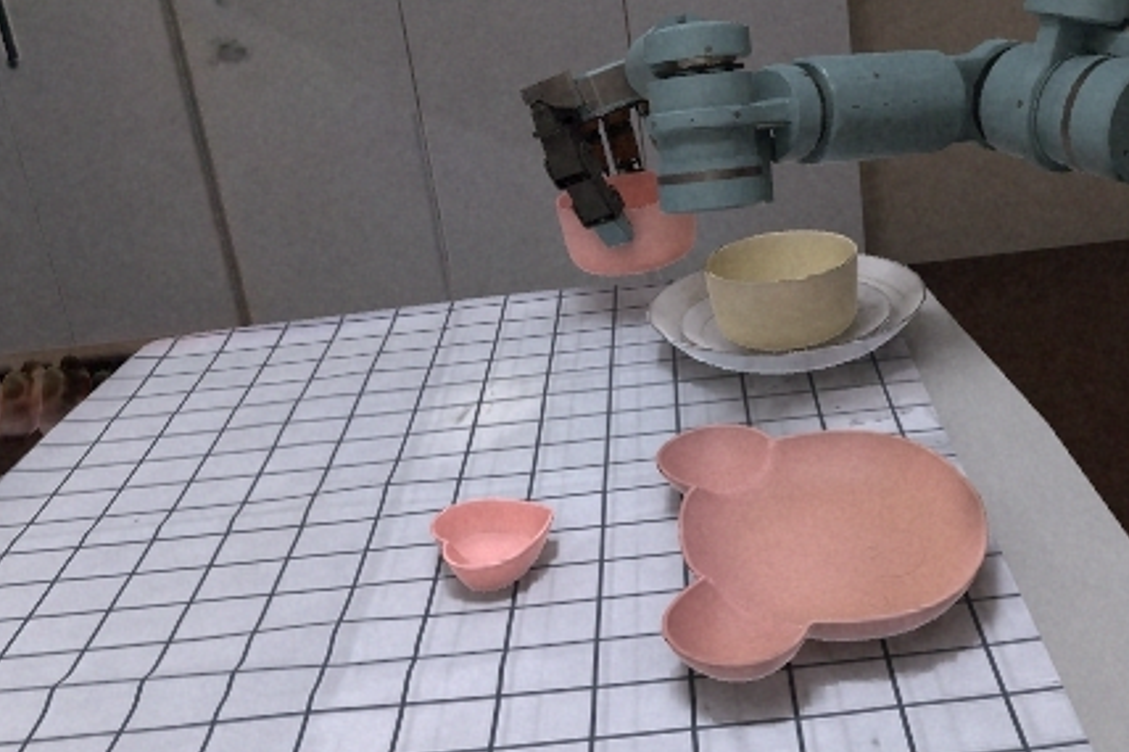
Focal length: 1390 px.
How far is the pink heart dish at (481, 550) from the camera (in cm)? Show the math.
True span: about 5.7 cm
Opposite edges: (437, 544), (542, 544)
Span in the image = 542 - 437 = 105 px
Depth = focal length * true span / span in the image = 1390 * 5.7 / 105 = 75.5 cm
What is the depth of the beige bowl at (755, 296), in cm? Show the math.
True span: about 10.2 cm
Opposite edges: (709, 298), (856, 283)
Span in the image = sqrt((856 - 709)^2 + (298 - 283)^2) = 148 px
Depth = focal length * true span / span in the image = 1390 * 10.2 / 148 = 95.8 cm
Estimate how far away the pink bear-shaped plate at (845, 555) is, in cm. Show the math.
True span: about 15.2 cm
Opposite edges: (683, 554), (986, 544)
Span in the image = sqrt((986 - 683)^2 + (554 - 544)^2) = 303 px
Depth = focal length * true span / span in the image = 1390 * 15.2 / 303 = 69.7 cm
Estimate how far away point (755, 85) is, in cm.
84.7
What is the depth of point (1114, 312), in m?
2.741
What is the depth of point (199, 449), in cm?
96.2
